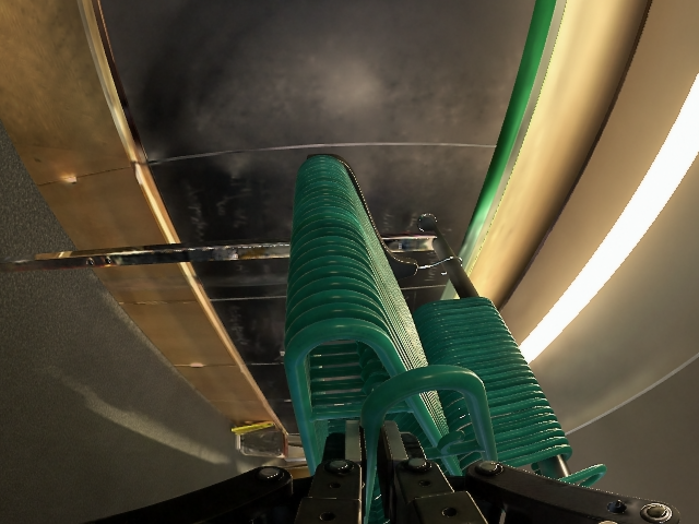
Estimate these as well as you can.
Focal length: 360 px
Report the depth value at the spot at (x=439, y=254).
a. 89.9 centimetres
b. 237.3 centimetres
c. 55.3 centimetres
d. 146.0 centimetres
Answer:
c
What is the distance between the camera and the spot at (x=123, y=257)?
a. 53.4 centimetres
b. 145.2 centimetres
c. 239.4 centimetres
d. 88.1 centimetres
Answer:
a
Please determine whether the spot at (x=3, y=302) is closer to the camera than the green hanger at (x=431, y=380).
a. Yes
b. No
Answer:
b
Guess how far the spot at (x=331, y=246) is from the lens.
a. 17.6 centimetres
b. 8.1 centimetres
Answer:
a
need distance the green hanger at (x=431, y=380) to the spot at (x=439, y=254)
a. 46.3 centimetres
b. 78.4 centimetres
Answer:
a
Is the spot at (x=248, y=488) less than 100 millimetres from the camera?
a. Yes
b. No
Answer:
a
